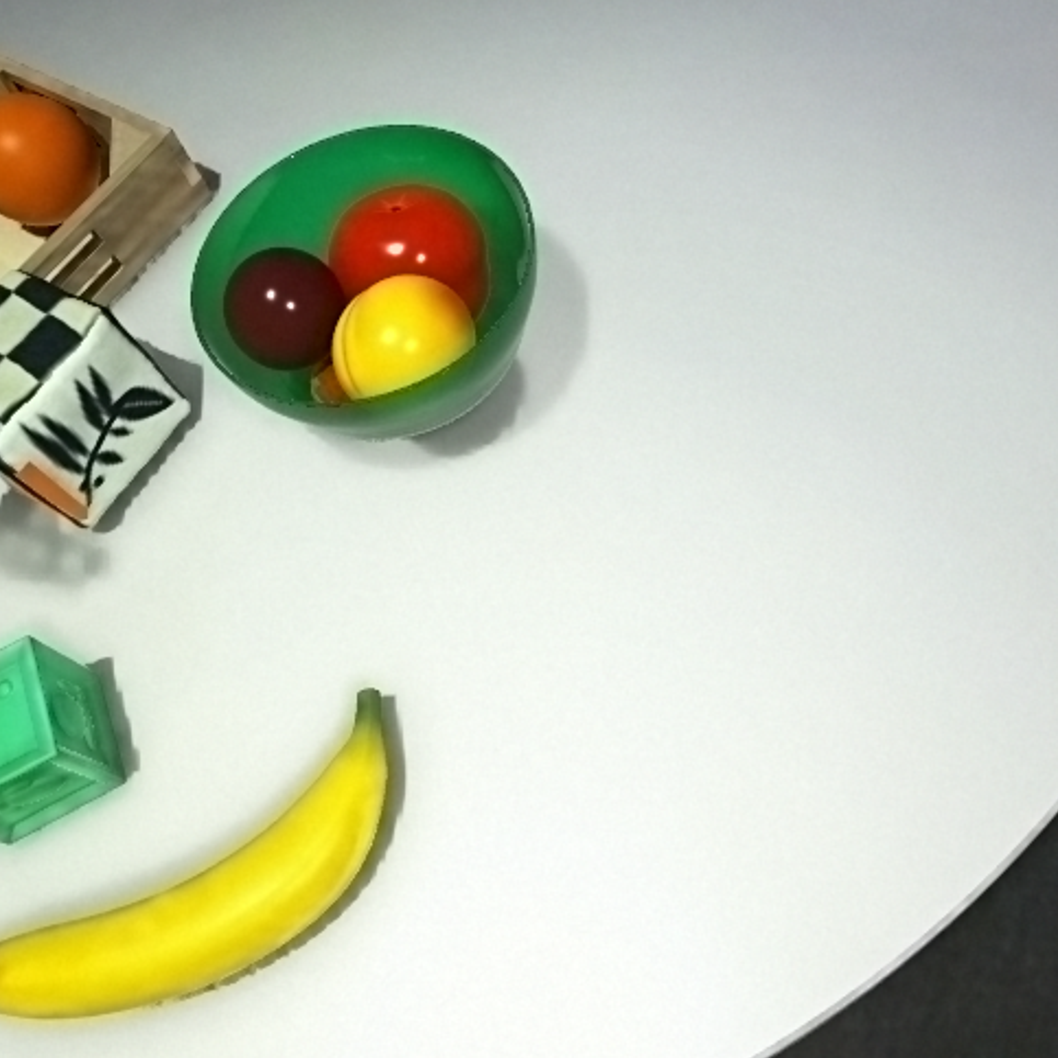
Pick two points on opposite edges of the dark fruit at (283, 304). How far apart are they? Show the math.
Real span ≈ 5.3 cm
Edge pixels: (263, 365), (302, 250)
Span in the image = √((302 − 263)² + (365 − 250)²) = 121 px
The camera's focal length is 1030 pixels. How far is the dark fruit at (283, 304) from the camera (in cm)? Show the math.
Distance from the camera = focal length × real span / span in the image = 1030 × 5.3 / 121 = 45.1 cm
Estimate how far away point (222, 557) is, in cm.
47.8
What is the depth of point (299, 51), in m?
0.645
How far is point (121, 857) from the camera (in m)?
0.418
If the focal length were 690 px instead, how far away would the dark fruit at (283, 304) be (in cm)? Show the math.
Distance from the camera = focal length × real span / span in the image = 690 × 5.3 / 121 = 30.2 cm
